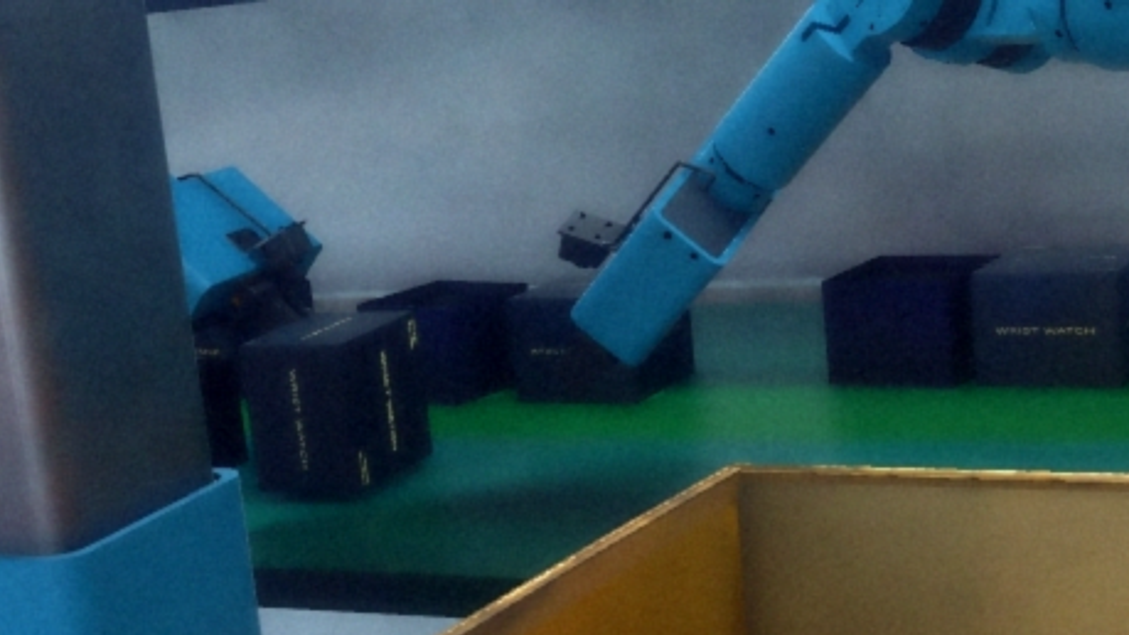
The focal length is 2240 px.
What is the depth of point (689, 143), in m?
1.806
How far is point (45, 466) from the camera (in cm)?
92.9
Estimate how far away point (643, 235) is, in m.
1.133
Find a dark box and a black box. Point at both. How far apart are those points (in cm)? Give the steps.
Dark box: pixel (1076, 328), depth ≈ 137.7 cm
Black box: pixel (340, 407), depth ≈ 132.3 cm
Difference in the image plane ≈ 45.5 cm
Depth difference = 137.7 - 132.3 = 5.4 cm
Total distance = √(difference in the image plane² + depth difference²) = √(45.5² + 5.4²) = 45.8 cm
